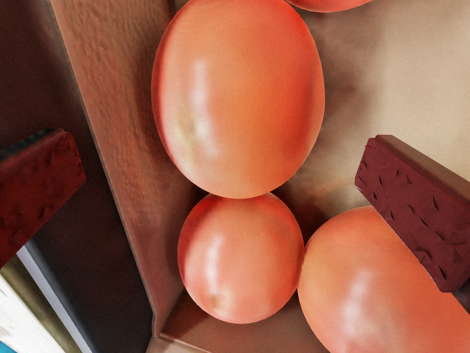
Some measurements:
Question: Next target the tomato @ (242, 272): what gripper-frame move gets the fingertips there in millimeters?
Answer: You'd move 8 millimetres to the right, 76 millimetres down and 18 millimetres forward.

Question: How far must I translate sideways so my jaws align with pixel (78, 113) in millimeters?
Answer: For pixel (78, 113): 60 millimetres to the left.

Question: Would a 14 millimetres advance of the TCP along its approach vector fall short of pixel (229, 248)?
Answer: yes

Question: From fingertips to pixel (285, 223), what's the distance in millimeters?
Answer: 81 millimetres, roughly.

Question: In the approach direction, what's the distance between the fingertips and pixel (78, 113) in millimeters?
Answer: Something like 32 millimetres.

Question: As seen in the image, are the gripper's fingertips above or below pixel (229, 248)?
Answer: The gripper's fingertips appear above pixel (229, 248) in the image.

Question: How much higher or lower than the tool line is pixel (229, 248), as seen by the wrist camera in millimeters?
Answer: Around 66 millimetres down, I think.

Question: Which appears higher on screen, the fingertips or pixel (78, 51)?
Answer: Pixel (78, 51) is higher in the camera image.

